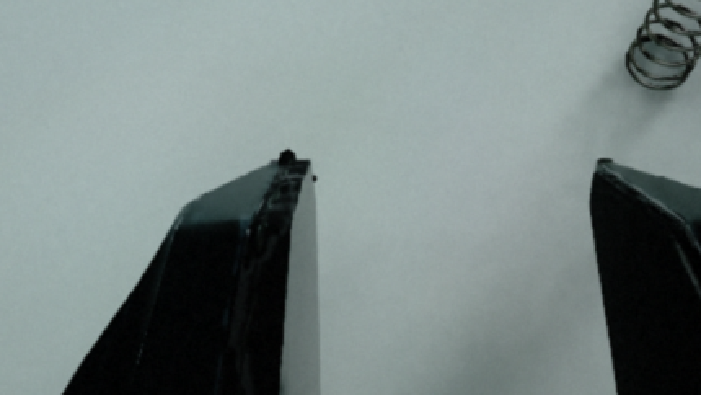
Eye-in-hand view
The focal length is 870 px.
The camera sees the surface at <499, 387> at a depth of 18.3 centimetres.
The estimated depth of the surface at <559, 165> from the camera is 20.5 centimetres.
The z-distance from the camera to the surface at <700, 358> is 6.8 centimetres.
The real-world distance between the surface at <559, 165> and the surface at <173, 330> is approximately 15.4 centimetres.
